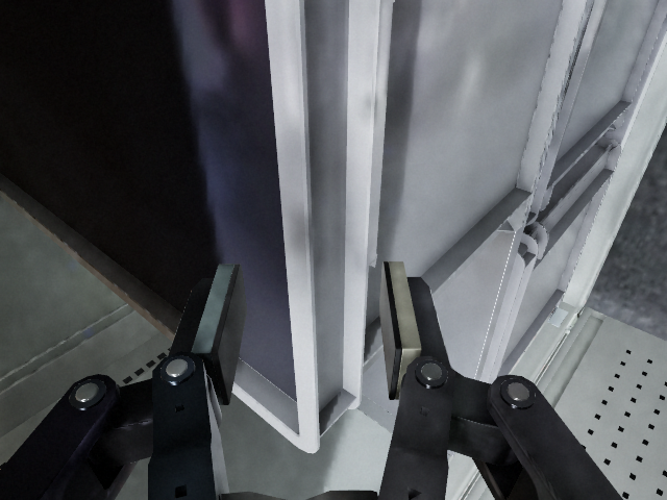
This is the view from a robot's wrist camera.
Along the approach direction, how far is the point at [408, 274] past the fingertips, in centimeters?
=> 14.1cm.
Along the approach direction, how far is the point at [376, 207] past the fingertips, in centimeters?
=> 7.7cm.
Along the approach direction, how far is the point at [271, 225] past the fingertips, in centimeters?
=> 7.5cm.
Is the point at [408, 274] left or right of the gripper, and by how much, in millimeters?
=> It comes to 59mm right.
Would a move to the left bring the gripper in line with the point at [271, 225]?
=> yes
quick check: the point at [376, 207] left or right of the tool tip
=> Confirmed: right.
